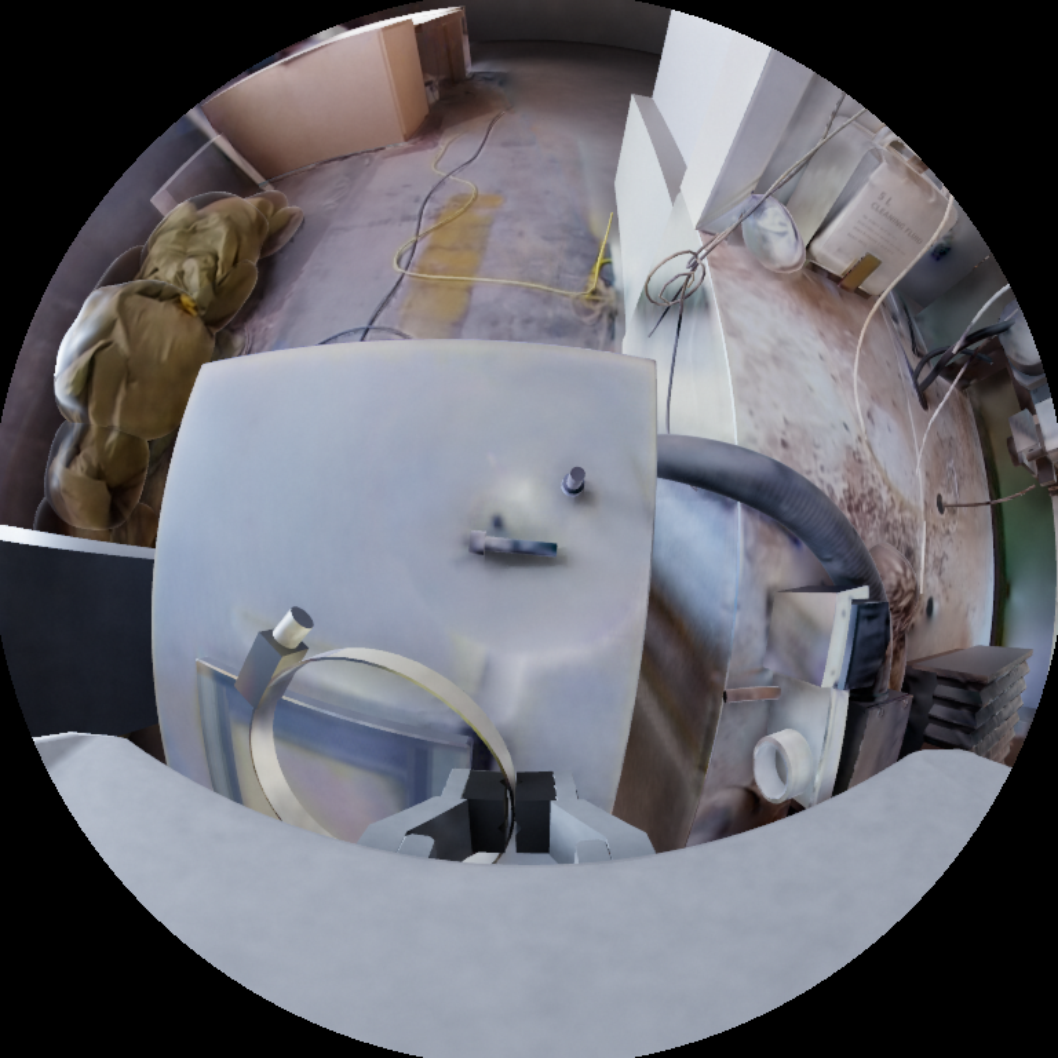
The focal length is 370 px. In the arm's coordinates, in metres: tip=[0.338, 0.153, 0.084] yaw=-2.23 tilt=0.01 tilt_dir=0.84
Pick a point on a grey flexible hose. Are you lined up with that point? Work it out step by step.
Grey flexible hose: at (743, 478)
Where the gripper would land: (517, 734)
Error right in the image ≈ 0.192 m
Error up in the image ≈ 0.141 m
Image right, in the arm's axes = (cos(yaw), sin(yaw)) = (cos(-2.23), sin(-2.23)) = (-0.612, -0.790)
Image up, in the arm's axes = (-sin(yaw), cos(yaw)) = (0.790, -0.612)
Move = error right · image right + error up · image up = 0.192 · (-0.612, -0.790) + 0.141 · (0.790, -0.612) = (-0.006, -0.238) m
Goal = tip + move = (0.338, 0.153) + (-0.006, -0.238) = (0.332, -0.085) m
Length of the move = √((-0.006)² + (-0.238)²) = 0.238 m
Lined up (within 0.02 m)? 0.238 ≥ 0.02, so no
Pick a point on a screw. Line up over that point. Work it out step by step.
Screw: at (540, 547)
Where the gripper would land: (517, 734)
Error right in the image ≈ 0.007 m
Error up in the image ≈ 0.070 m
Image right, in the arm's axes = (cos(yaw), sin(yaw)) = (cos(-2.23), sin(-2.23)) = (-0.612, -0.790)
Image up, in the arm's axes = (-sin(yaw), cos(yaw)) = (0.790, -0.612)
Move = error right · image right + error up · image up = 0.007 · (-0.612, -0.790) + 0.070 · (0.790, -0.612) = (0.051, -0.048) m
Goal = tip + move = (0.338, 0.153) + (0.051, -0.048) = (0.389, 0.105) m
Length of the move = √(0.051² + (-0.048)²) = 0.070 m
Already lined up (within 0.02 m)? 0.070 ≥ 0.02, so no
